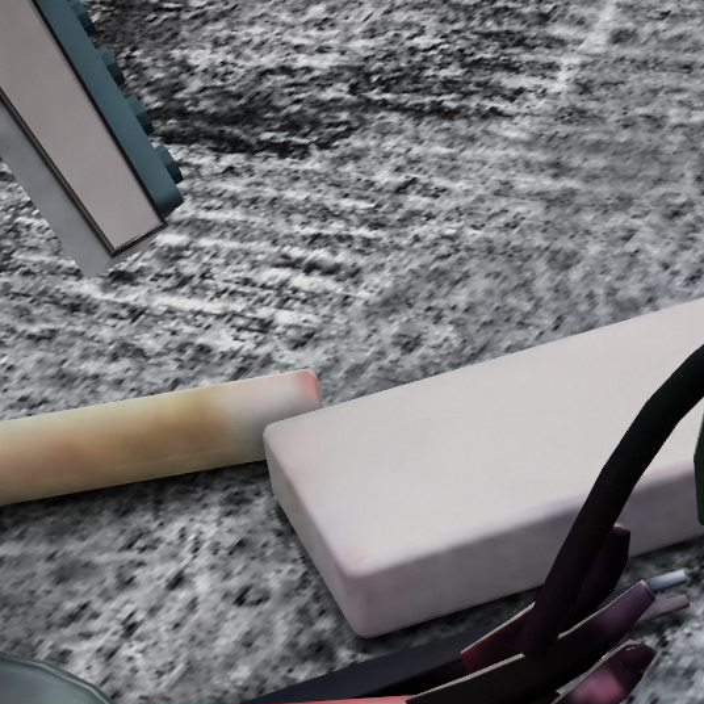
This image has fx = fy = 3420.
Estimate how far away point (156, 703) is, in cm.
48.5
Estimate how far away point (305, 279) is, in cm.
57.7
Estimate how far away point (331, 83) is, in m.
0.640
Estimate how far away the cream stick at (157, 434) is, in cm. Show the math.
Actual size ≈ 1.3 cm
Opposite edges: (151, 395), (165, 476)
Size in the image = √((165 − 151)² + (476 − 395)²) = 82 px
Depth = focal length × actual size ÷ size in the image = 3420 × 1.3 ÷ 82 = 54.2 cm
